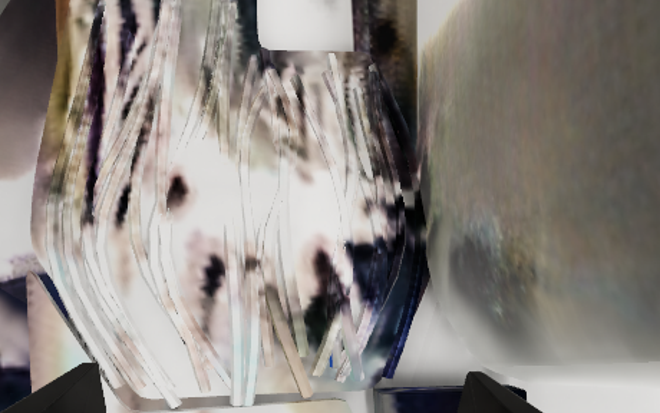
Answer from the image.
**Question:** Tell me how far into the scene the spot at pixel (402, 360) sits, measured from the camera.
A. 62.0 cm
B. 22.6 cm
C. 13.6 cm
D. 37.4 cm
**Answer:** B

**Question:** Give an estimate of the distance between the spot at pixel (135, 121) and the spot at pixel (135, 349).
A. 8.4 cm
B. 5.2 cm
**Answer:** A

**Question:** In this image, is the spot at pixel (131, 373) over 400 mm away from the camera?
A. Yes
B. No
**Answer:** B

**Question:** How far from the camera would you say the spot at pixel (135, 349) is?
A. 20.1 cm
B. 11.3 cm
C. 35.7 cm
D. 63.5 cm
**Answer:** A

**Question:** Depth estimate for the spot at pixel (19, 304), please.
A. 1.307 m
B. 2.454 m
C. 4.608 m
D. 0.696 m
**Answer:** D

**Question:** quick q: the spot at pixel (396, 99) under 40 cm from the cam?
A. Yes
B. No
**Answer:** A

